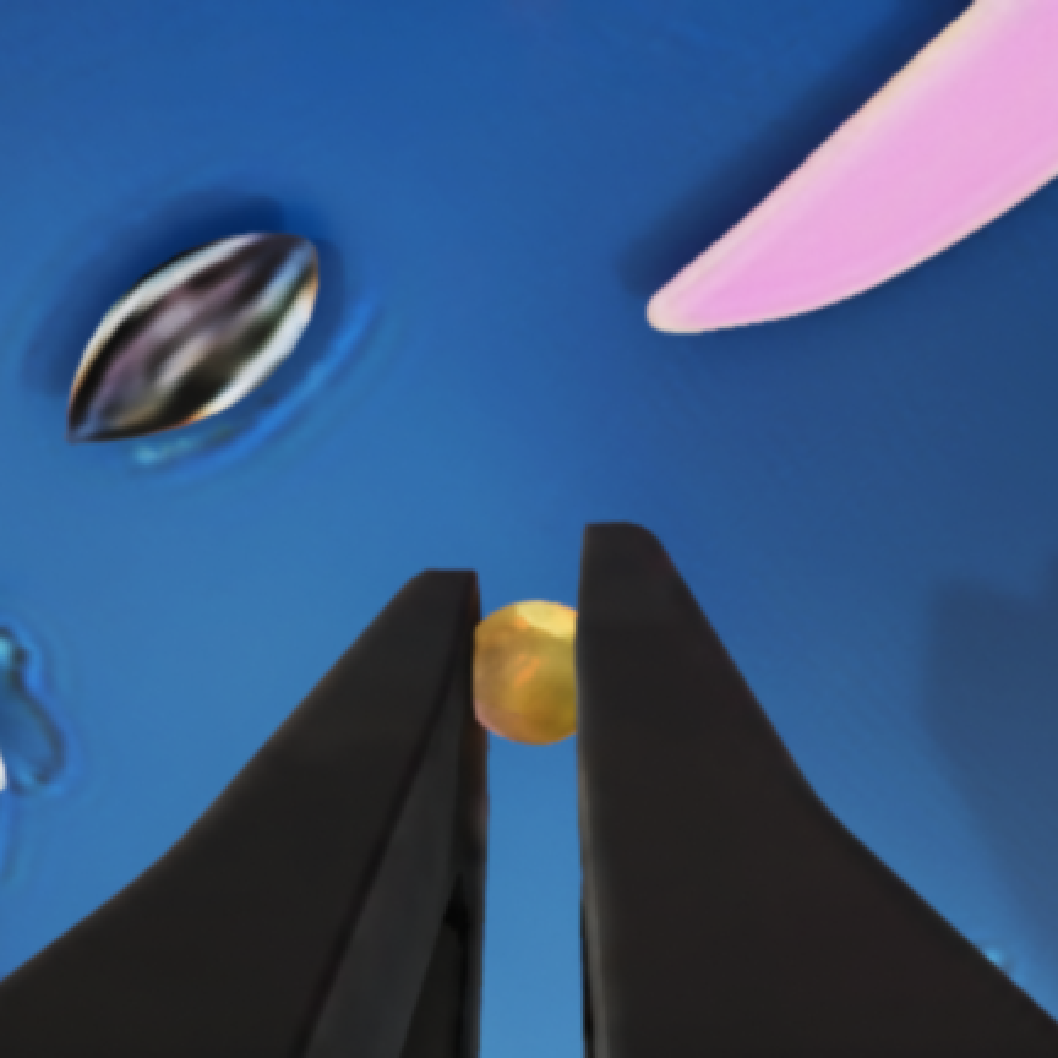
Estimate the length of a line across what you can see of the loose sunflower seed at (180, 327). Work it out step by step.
Actual size: about 1.1 cm
Opposite edges: (147, 274), (229, 406)
Apparent size = sqrt((229 - 147)^2 + (406 - 274)^2) = 155 px
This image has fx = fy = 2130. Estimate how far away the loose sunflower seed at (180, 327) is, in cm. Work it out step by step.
Distance = focal length * actual size / apparent size = 2130 * 1.1 / 155 = 15.1 cm
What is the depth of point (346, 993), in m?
0.065
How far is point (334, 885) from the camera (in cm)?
6.9
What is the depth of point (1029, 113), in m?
0.136
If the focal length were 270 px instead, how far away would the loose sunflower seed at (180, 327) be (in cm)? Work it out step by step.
Distance = focal length * actual size / apparent size = 270 * 1.1 / 155 = 1.9 cm
